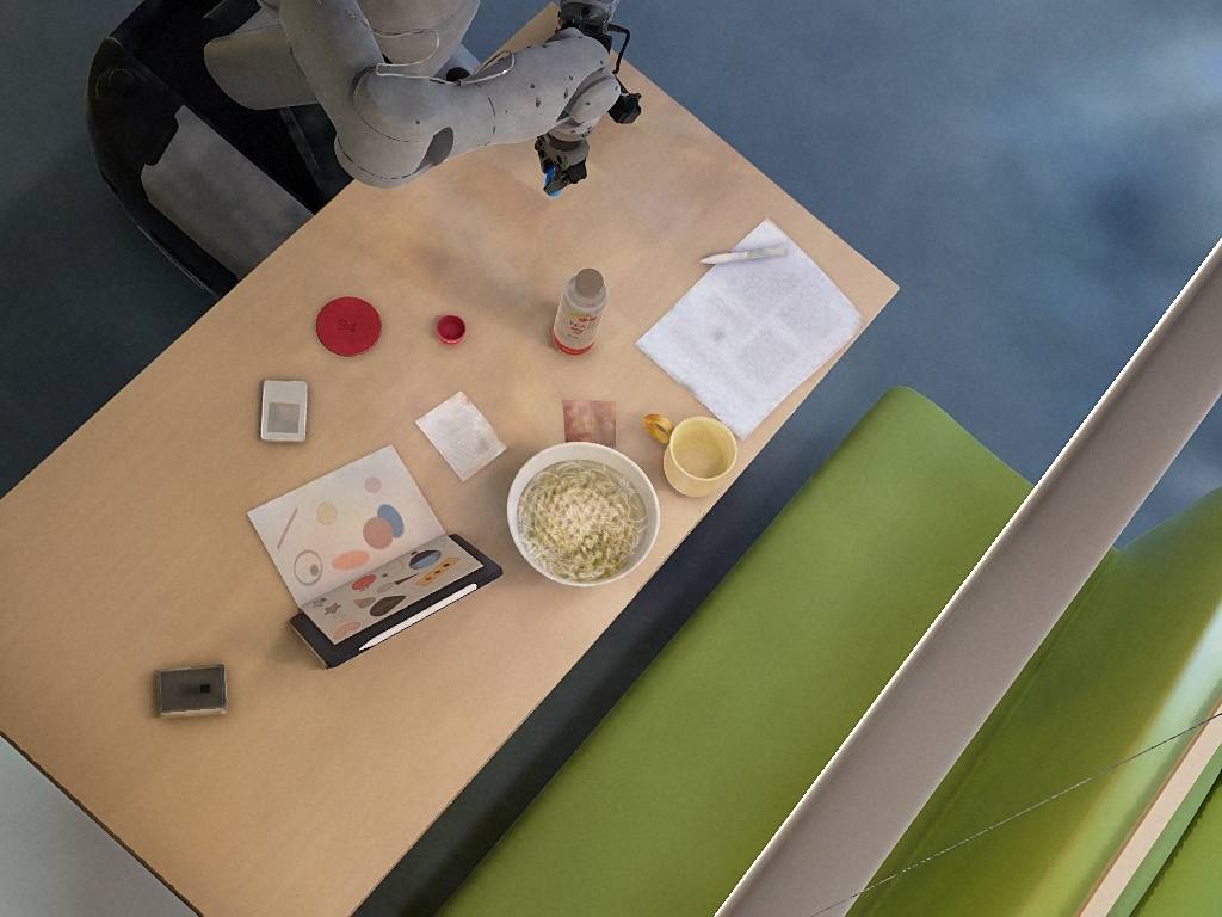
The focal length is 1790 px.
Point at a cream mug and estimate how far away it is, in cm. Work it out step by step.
Position in the image: (696, 467)
Edge pixels: (683, 419), (715, 490)
Apparent size = √((715 − 683)² + (490 − 419)²) = 78 px
Physical size ≈ 11.1 cm
Depth = focal length × physical size / apparent size = 1790 × 11.1 / 78 = 254.7 cm
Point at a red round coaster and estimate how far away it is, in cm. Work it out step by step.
Position in the image: (351, 334)
Edge pixels: (316, 326), (381, 326)
Apparent size = 381 − 316 = 65 px
Physical size ≈ 9.1 cm
Depth = focal length × physical size / apparent size = 1790 × 9.1 / 65 = 250.6 cm
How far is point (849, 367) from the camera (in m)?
3.452
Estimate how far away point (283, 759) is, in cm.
230.7
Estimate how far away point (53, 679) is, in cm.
230.3
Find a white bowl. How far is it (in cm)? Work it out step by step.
Position in the image: (555, 505)
Edge pixels: (507, 514), (659, 514)
Apparent size = 659 − 507 = 152 px
Physical size ≈ 20.4 cm
Depth = focal length × physical size / apparent size = 1790 × 20.4 / 152 = 240.2 cm
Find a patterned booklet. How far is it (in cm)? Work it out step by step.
Position in the image: (356, 574)
Edge pixels: (284, 582), (429, 505)
Apparent size = √((429 − 284)² + (582 − 505)²) = 164 px
Physical size ≈ 22.3 cm
Depth = focal length × physical size / apparent size = 1790 × 22.3 / 164 = 243.4 cm
